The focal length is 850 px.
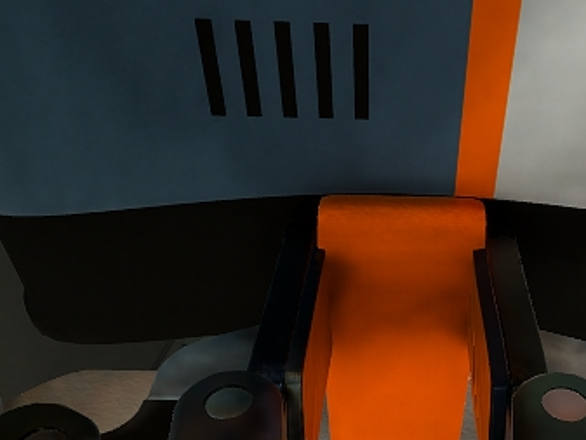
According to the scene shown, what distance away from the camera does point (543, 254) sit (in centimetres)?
14.0

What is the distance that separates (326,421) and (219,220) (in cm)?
10.5

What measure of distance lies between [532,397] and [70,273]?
0.099m

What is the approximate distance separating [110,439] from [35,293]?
86mm

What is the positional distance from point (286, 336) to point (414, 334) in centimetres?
3.5

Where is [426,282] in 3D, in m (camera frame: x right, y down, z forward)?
(0.020, 0.010, 0.129)

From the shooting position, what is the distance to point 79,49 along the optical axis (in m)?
0.116

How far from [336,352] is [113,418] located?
0.106m

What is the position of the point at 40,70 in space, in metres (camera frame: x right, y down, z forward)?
(-0.034, -0.021, 0.121)

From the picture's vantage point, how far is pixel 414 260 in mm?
126

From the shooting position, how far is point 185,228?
0.474 feet

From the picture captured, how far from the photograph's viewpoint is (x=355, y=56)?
110 millimetres

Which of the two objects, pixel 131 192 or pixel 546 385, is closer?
pixel 546 385

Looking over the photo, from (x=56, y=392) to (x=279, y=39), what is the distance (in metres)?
0.150

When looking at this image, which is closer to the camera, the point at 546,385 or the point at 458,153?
the point at 546,385

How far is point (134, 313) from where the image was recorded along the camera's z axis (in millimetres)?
168

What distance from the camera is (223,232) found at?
0.471 feet

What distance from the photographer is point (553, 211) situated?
0.132 metres

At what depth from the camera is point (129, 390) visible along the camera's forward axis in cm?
23.5

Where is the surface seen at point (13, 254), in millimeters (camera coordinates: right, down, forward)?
(-53, 6, 174)
